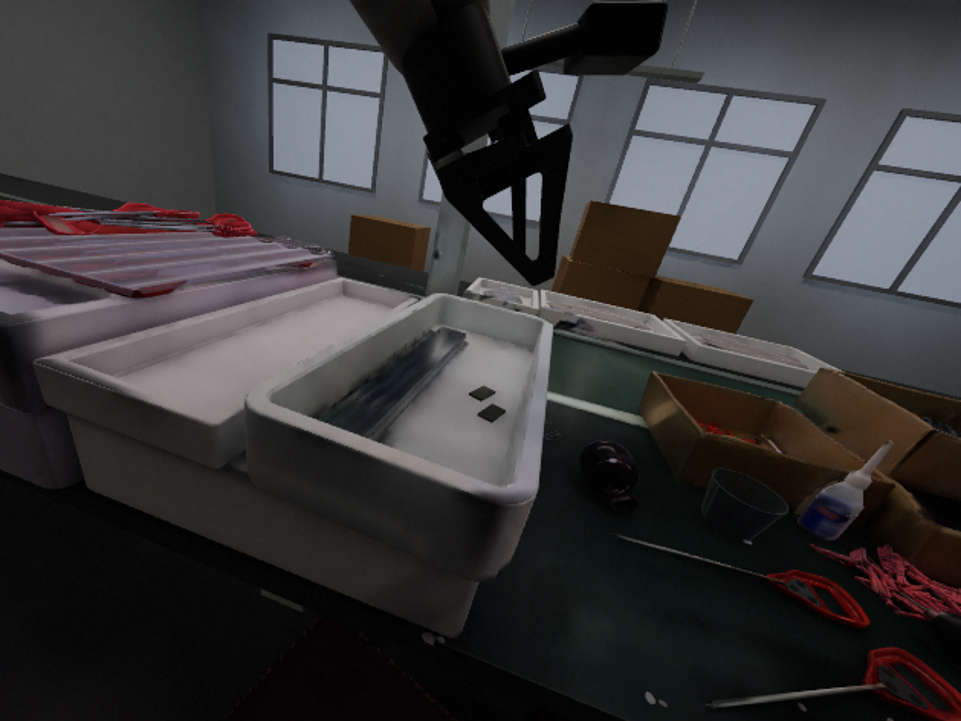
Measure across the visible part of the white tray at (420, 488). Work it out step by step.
Actual span ~ 17.0 cm
Opposite edges: (292, 366), (540, 463)
Span in pixels = sqrt((540 - 292)**2 + (463 - 366)**2) = 266 px
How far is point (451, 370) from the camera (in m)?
0.40
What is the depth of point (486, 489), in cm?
17.1
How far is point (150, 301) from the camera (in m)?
0.31
